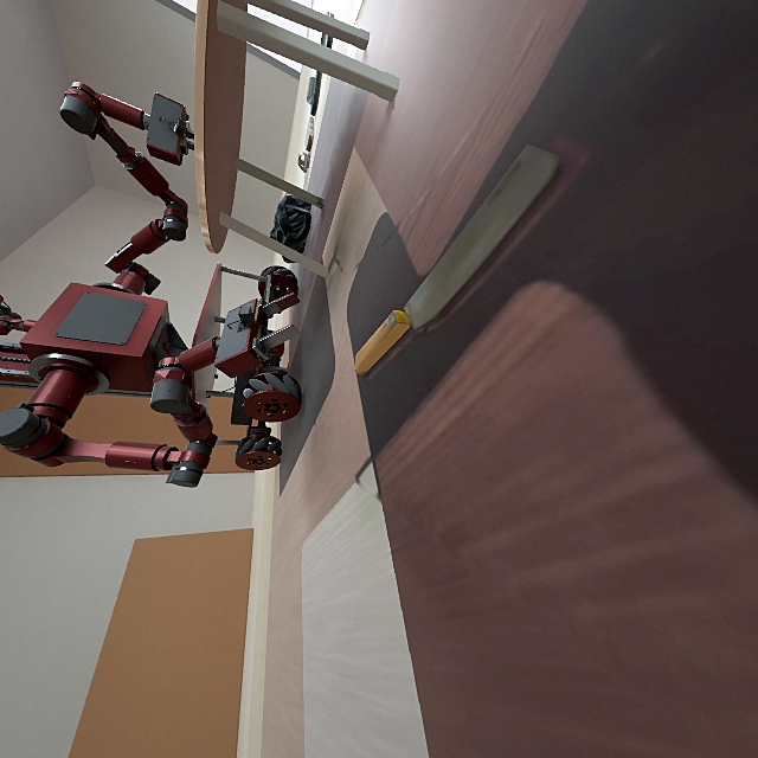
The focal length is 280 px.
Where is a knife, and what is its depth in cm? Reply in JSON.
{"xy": [455, 271], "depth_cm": 28.0}
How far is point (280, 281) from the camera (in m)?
1.25
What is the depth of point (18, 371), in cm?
96.0
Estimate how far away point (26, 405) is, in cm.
72.1
